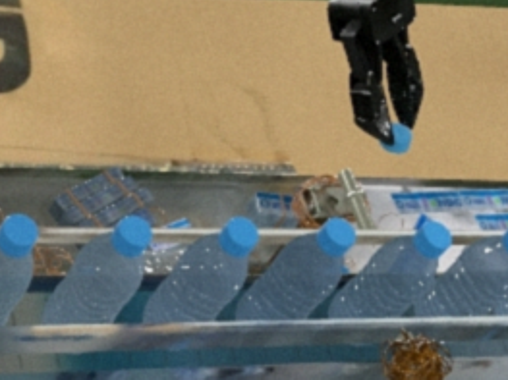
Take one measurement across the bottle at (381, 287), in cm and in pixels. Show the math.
Actual span ~ 6.0 cm
Endpoints: (362, 268), (405, 311)
Span in pixels = sqrt((405 - 362)**2 + (311 - 268)**2) = 61 px
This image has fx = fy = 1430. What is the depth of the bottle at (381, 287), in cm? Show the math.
Distance from the camera = focal length * actual span / span in pixels = 1430 * 6.0 / 61 = 140.7 cm
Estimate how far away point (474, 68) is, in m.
2.187
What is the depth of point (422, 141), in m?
2.043
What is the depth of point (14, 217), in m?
1.232
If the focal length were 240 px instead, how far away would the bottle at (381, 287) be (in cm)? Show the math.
Distance from the camera = focal length * actual span / span in pixels = 240 * 6.0 / 61 = 23.6 cm
